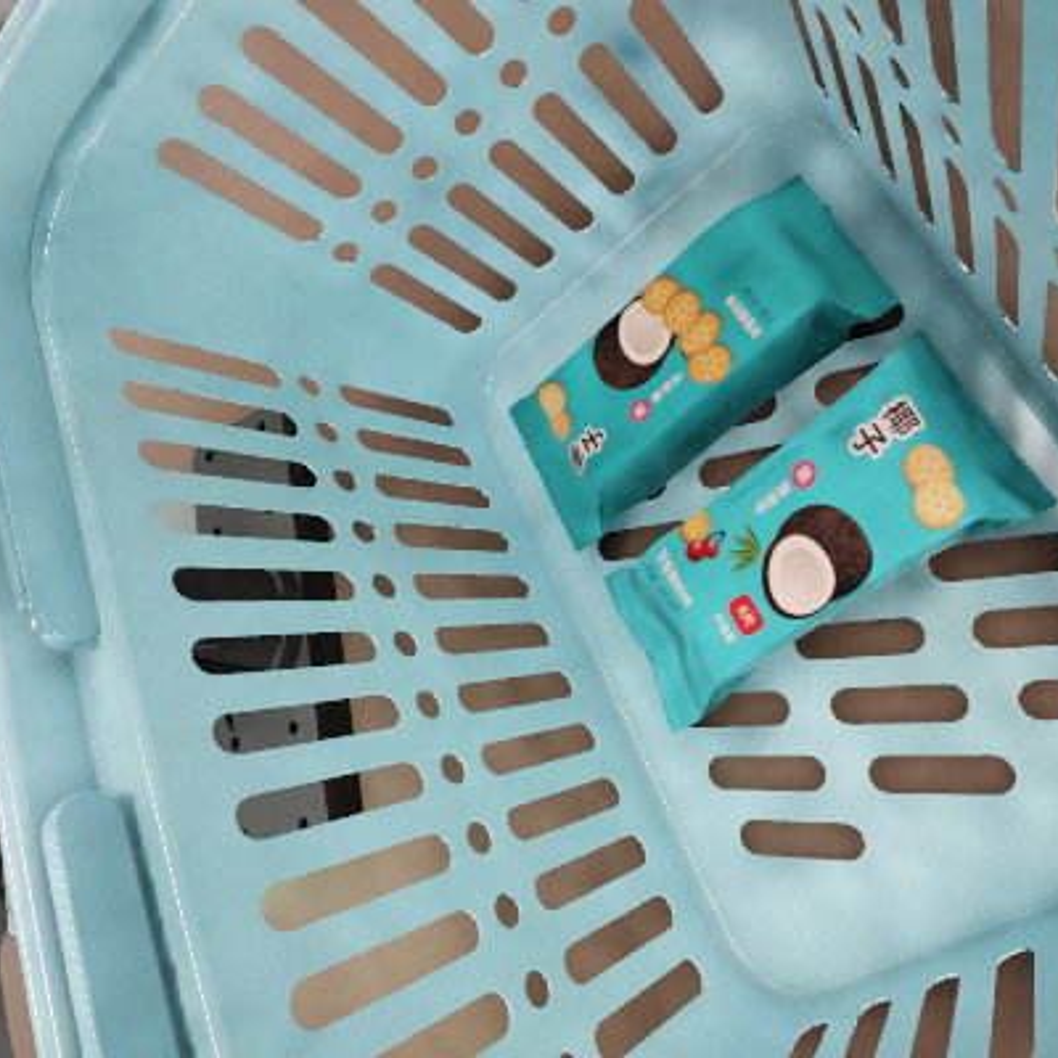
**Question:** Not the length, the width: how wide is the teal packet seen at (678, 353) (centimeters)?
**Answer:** 5.2 centimeters

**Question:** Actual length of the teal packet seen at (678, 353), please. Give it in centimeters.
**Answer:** 12.4 centimeters

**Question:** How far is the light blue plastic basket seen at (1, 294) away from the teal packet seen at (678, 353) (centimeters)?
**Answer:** 17.9 centimeters

